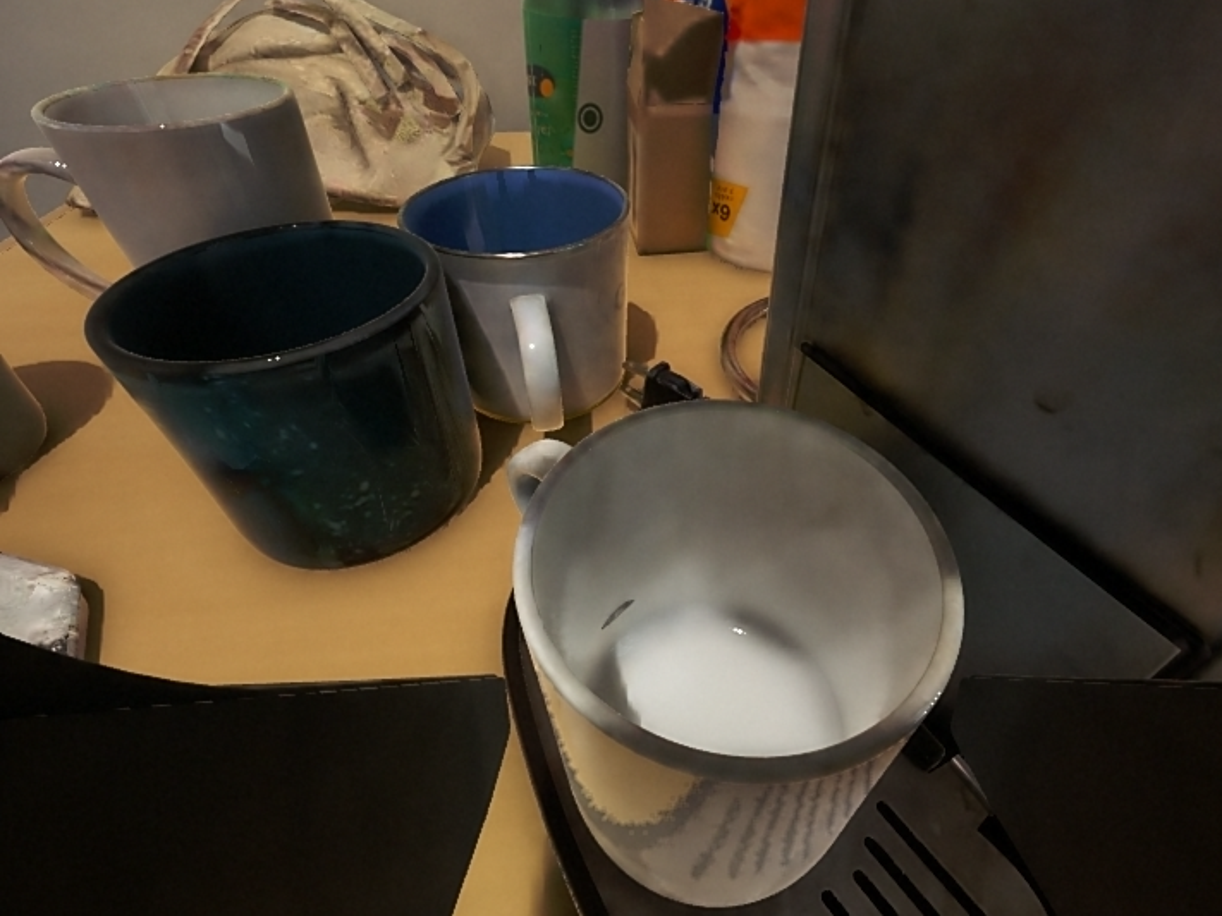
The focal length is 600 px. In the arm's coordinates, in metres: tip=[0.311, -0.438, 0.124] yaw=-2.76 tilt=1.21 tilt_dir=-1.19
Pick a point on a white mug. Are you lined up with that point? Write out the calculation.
White mug: pixel (770, 700)
Going straight down, the gripper lands at: (708, 825)
Gap right in the image ≈ 0.018 m
Gap up in the image ≈ 0.029 m
Image right, in the arm's axes = (cos(yaw), sin(yaw)) = (cos(-2.76), sin(-2.76)) = (-0.928, -0.372)
Image up, in the arm's axes = (-sin(yaw), cos(yaw)) = (0.372, -0.928)
Move = gap right × image right + gap up × image up = 0.018 × (-0.928, -0.372) + 0.029 × (0.372, -0.928) = (-0.006, -0.034) m
New position = tip + move = (0.311, -0.438) + (-0.006, -0.034) = (0.305, -0.472) m
Distance to move = √((-0.006)² + (-0.034)²) = 0.035 m
Lined up (within 0.02 m)? 0.035 ≥ 0.02, so no
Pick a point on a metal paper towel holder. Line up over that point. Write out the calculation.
Metal paper towel holder: pixel (729, 332)
Going straight down, the gripper lands at: (708, 825)
Gap right in the image ≈ 0.026 m
Gap up in the image ≈ 0.235 m
Image right, in the arm's axes = (cos(yaw), sin(yaw)) = (cos(-2.76), sin(-2.76)) = (-0.928, -0.372)
Image up, in the arm's axes = (-sin(yaw), cos(yaw)) = (0.372, -0.928)
Move = gap right × image right + gap up × image up = 0.026 × (-0.928, -0.372) + 0.235 × (0.372, -0.928) = (0.063, -0.228) m
New position = tip + move = (0.311, -0.438) + (0.063, -0.228) = (0.374, -0.666) m
Distance to move = √(0.063² + (-0.228)²) = 0.237 m
Lined up to begin with (within 0.02 m)? 0.237 ≥ 0.02, so no
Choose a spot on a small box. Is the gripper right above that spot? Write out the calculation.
Small box: pixel (676, 131)
Going straight down, the gripper lands at: (708, 825)
Gap right in the image ≈ -0.003 m
Gap up in the image ≈ 0.352 m
Image right, in the arm's axes = (cos(yaw), sin(yaw)) = (cos(-2.76), sin(-2.76)) = (-0.928, -0.372)
Image up, in the arm's axes = (-sin(yaw), cos(yaw)) = (0.372, -0.928)
Move = gap right × image right + gap up × image up = -0.003 × (-0.928, -0.372) + 0.352 × (0.372, -0.928) = (0.134, -0.326) m
New position = tip + move = (0.311, -0.438) + (0.134, -0.326) = (0.445, -0.764) m
Distance to move = √(0.134² + (-0.326)²) = 0.352 m
Lined up (within 0.02 m)? 0.352 ≥ 0.02, so no
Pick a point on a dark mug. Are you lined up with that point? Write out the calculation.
Dark mug: pixel (336, 397)
Going straight down, the gripper lands at: (708, 825)
Gap right in the image ≈ -0.107 m
Gap up in the image ≈ 0.093 m
Image right, in the arm's axes = (cos(yaw), sin(yaw)) = (cos(-2.76), sin(-2.76)) = (-0.928, -0.372)
Image up, in the arm's axes = (-sin(yaw), cos(yaw)) = (0.372, -0.928)
Move = gap right × image right + gap up × image up = -0.107 × (-0.928, -0.372) + 0.093 × (0.372, -0.928) = (0.134, -0.047) m
New position = tip + move = (0.311, -0.438) + (0.134, -0.047) = (0.445, -0.485) m
Distance to move = √(0.134² + (-0.047)²) = 0.142 m
Lined up (within 0.02 m)? 0.142 ≥ 0.02, so no
